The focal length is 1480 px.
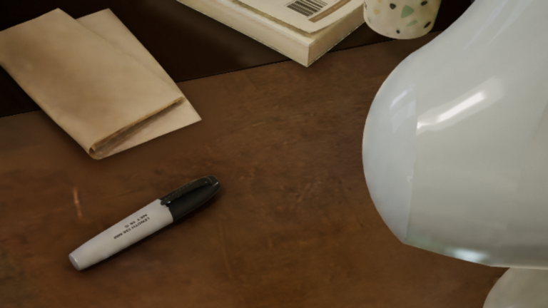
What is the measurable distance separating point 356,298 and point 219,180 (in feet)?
0.502

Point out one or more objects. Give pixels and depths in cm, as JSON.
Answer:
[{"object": "folded brown paper", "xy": [108, 110], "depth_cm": 120.2}, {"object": "marker", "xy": [103, 245], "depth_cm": 111.9}]

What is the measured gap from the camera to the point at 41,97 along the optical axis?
1.218 m

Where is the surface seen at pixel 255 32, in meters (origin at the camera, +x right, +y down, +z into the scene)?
(-0.016, -0.107, 1.296)

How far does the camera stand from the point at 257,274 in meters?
1.130

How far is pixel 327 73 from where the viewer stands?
1274 millimetres

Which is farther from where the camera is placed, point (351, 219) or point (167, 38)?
point (167, 38)

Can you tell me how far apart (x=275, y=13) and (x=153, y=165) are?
0.184 metres

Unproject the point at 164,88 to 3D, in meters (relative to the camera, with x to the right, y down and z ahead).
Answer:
(-0.091, -0.055, 1.234)

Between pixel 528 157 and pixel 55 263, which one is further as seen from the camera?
pixel 55 263

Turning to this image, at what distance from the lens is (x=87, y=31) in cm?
129.3

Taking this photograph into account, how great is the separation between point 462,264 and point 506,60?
0.502 meters

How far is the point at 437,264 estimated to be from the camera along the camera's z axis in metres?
1.150

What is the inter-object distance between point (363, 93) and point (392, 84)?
22.15 inches

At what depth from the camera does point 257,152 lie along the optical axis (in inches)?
47.64

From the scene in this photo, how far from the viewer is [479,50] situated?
0.678 meters

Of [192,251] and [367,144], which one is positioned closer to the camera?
[367,144]

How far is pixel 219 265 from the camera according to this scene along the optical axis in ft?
3.715
